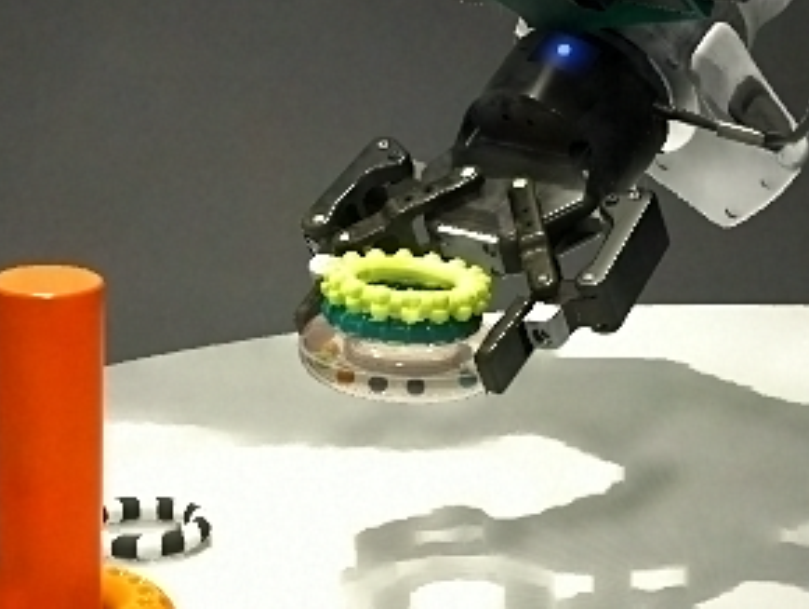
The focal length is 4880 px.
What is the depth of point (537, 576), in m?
1.984
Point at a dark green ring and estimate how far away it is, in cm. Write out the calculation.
Position in the image: (400, 333)
Endpoints: (323, 316), (476, 333)
Size in pixels = √((476 - 323)² + (333 - 316)²) = 154 px
Physical size ≈ 6.1 cm
Distance = focal length · physical size / size in pixels = 4880 · 6.1 / 154 = 193.3 cm
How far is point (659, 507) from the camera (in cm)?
206.9
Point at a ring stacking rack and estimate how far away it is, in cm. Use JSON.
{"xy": [40, 479], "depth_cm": 171.3}
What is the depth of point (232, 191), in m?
3.462
